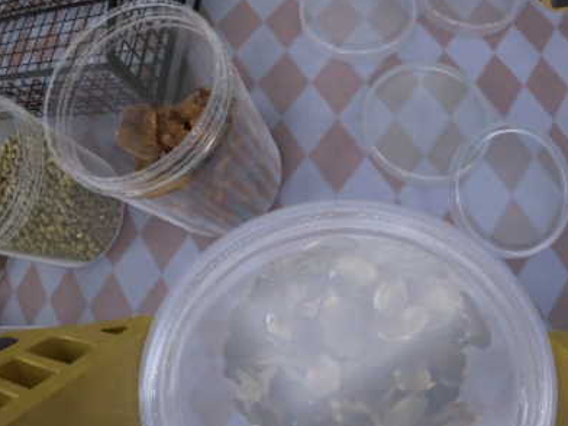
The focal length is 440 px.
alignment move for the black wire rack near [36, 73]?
Slide 18.6 cm to the left and 4.3 cm up.
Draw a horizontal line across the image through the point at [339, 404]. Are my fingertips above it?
Yes.
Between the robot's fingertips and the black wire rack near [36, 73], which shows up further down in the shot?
In the shot, the robot's fingertips appear further down.
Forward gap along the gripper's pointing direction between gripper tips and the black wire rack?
The black wire rack is 13.9 cm ahead.
